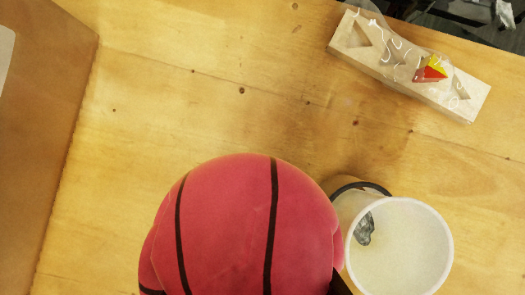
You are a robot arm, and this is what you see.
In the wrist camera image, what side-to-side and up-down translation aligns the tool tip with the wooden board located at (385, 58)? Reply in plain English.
Centering the claw on the wooden board located at (385, 58) means moving it 157 millimeters to the right and 179 millimeters up.
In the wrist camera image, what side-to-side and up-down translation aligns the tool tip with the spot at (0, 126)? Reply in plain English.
Centering the claw on the spot at (0, 126) means moving it 232 millimeters to the left and 85 millimeters up.
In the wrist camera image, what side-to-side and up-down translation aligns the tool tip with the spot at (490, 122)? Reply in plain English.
Centering the claw on the spot at (490, 122) means moving it 316 millimeters to the right and 101 millimeters up.
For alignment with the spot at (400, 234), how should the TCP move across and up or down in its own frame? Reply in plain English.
To center the spot at (400, 234) on the tool axis, the gripper moves 145 millimeters to the right and 24 millimeters down.
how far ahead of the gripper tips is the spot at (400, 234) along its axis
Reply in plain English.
The spot at (400, 234) lies ahead of the gripper tips, along the gripper axis, by 103 millimeters.
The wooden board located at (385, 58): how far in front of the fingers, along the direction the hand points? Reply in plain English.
The approach depth from the fingertips to the wooden board located at (385, 58) is about 147 millimeters.
